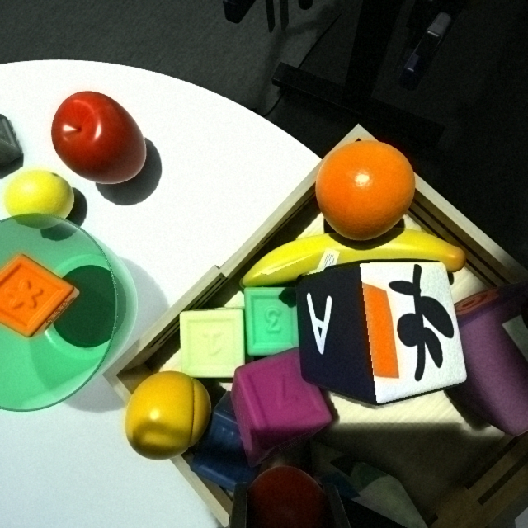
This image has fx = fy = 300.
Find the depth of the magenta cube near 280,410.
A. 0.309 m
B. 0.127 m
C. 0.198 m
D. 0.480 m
C.
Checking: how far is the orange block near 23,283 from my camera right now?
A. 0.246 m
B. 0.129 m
A.
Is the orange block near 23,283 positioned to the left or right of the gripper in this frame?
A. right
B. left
B.
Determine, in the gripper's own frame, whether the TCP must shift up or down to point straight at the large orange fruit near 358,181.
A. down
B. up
B.
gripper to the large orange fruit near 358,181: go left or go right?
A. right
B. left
A.
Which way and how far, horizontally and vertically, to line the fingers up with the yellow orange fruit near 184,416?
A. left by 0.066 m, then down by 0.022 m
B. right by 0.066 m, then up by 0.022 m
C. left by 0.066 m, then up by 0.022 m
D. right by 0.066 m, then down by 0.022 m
C.
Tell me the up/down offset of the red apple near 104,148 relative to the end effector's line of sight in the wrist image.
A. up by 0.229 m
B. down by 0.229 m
A.
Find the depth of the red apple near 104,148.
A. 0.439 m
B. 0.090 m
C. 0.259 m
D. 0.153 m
C.
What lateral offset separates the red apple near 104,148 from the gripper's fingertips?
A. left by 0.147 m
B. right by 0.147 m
A.
